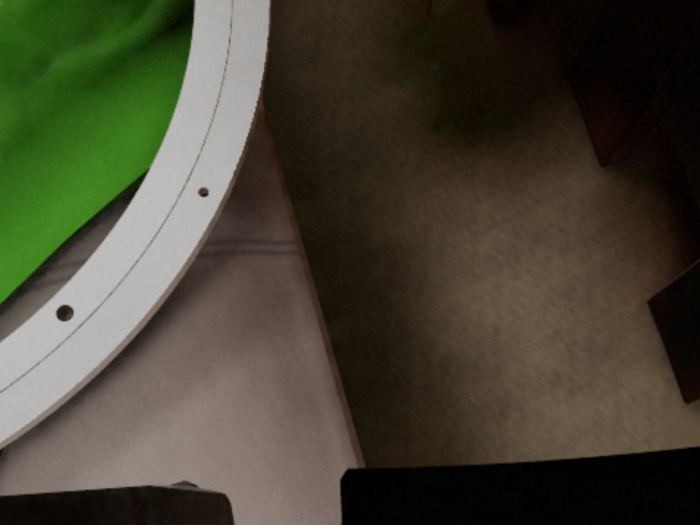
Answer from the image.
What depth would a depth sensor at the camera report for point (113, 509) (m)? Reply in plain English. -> The distance from the camera to point (113, 509) is 0.061m.
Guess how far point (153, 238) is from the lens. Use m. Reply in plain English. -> From where the picture was taken, point (153, 238) is about 0.300m away.
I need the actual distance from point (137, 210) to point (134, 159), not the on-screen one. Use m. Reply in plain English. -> The 3D distance between point (137, 210) and point (134, 159) comes to 0.036m.
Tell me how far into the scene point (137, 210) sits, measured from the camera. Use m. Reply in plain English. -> The distance between the lens and point (137, 210) is 0.303m.
